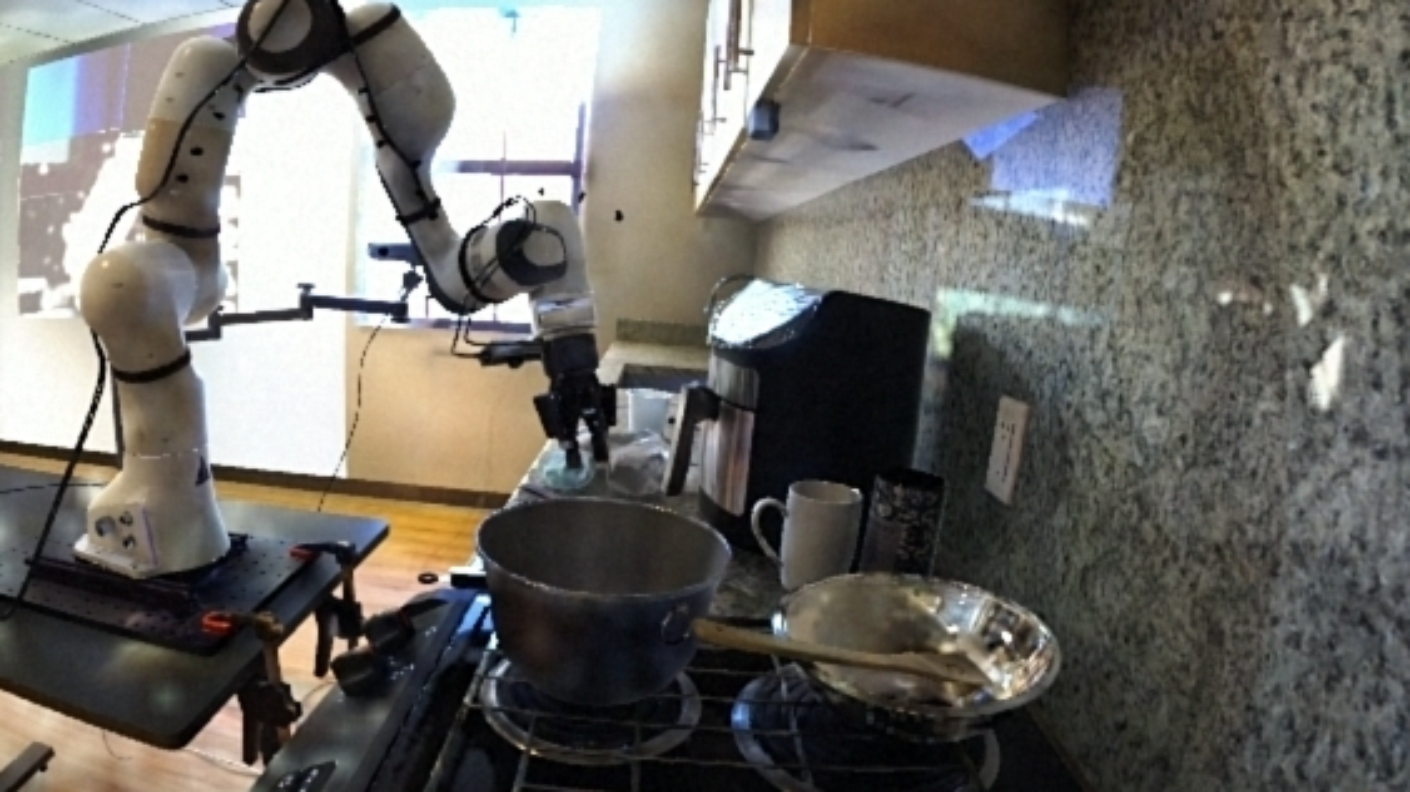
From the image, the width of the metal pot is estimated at 15.9 cm.
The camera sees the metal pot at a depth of 47.9 cm.
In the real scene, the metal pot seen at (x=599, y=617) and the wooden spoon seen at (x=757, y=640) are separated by 11.0 cm, point to point.
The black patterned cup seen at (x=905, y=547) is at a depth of 77.6 cm.
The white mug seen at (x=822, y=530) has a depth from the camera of 80.9 cm.
